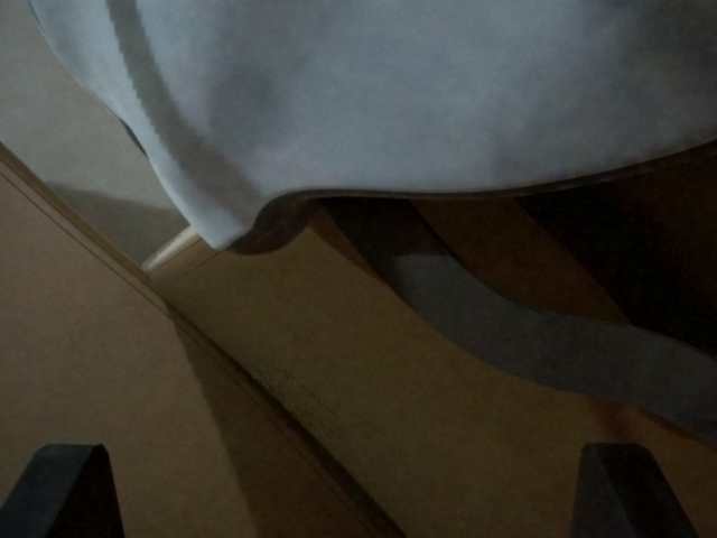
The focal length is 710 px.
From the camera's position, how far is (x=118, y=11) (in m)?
0.086

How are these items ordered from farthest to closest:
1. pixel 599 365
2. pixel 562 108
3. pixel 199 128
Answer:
pixel 599 365, pixel 199 128, pixel 562 108

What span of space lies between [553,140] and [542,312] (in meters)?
0.050

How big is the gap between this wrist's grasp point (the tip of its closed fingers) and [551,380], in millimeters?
53

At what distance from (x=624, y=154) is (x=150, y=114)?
6.0cm

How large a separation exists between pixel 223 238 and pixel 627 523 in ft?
0.243

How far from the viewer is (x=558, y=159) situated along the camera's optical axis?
71 millimetres

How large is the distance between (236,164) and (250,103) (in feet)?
0.045

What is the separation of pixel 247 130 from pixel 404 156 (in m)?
0.021

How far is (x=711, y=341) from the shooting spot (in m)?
0.137

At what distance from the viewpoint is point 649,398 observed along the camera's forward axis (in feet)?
0.406

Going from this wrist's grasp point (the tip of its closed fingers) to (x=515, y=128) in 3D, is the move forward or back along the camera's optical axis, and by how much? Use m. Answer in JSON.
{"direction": "back", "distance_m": 0.017}

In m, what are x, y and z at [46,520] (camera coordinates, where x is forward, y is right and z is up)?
(0.066, -0.029, -0.023)

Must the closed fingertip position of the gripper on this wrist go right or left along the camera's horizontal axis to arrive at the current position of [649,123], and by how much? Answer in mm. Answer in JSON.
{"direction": "right", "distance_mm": 29}

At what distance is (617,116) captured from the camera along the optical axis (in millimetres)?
66

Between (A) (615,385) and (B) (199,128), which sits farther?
(A) (615,385)

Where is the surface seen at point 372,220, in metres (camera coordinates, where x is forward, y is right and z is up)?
(0.114, 0.002, 0.008)

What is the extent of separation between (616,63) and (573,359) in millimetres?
70

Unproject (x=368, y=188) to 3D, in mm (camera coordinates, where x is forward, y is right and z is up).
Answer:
(85, 1, 10)

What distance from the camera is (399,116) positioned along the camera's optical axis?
0.074 meters

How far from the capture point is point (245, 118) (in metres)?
0.085

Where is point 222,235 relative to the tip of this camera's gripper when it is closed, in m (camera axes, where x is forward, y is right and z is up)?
(0.029, -0.020, 0.032)

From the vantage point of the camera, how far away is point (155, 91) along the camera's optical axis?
89 millimetres

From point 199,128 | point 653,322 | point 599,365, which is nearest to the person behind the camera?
point 199,128

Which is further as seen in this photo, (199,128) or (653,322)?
(653,322)

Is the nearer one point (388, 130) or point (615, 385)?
point (388, 130)

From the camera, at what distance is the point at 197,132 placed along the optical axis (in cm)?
9.0
